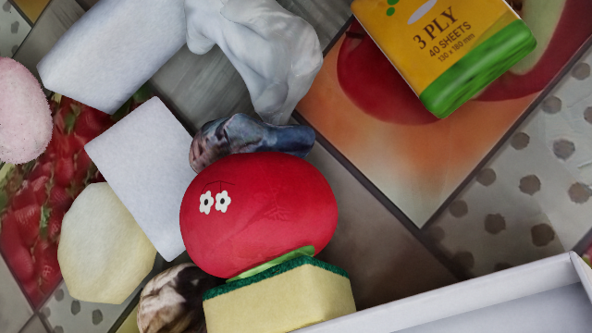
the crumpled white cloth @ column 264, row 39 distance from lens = 36.6cm.
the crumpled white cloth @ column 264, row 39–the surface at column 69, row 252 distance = 17.0cm.
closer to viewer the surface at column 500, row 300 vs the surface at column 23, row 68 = The surface at column 500, row 300.
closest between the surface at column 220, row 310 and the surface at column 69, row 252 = The surface at column 220, row 310.
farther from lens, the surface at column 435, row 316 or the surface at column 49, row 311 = The surface at column 49, row 311.
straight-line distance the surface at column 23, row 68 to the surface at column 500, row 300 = 32.4cm.
